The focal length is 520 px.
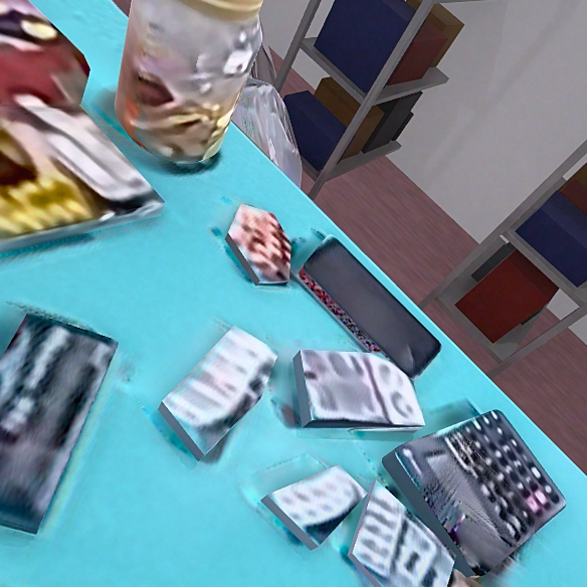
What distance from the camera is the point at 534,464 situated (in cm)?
48.5

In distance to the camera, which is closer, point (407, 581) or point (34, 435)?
point (34, 435)

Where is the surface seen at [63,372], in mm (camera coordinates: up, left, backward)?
(-54, 157, -360)

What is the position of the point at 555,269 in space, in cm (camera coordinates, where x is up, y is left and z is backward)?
(8.5, -93.8, -187.6)

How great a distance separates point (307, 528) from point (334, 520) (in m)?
0.02

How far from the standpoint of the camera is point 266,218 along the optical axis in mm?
542

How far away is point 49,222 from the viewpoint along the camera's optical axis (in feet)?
1.38

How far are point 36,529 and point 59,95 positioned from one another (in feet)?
1.27

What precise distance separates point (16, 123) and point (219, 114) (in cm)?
18.1

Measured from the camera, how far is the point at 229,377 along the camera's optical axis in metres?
0.41

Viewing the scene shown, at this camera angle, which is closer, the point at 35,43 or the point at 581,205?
the point at 35,43

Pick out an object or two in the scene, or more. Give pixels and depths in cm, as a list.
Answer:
- dark rectangular slab (40,358): 35.9 cm
- jar (169,52): 45.0 cm
- black phone (407,350): 51.2 cm
- black calculator (446,469): 43.7 cm
- reddish tablet strip (266,257): 50.9 cm

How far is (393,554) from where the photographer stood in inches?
15.15

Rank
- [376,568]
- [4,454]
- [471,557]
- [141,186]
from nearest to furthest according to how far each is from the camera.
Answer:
1. [4,454]
2. [376,568]
3. [471,557]
4. [141,186]

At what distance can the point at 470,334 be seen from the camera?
2169 mm

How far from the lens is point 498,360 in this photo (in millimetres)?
2138

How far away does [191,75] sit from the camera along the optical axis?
0.46 m

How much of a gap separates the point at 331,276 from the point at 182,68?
0.772 ft
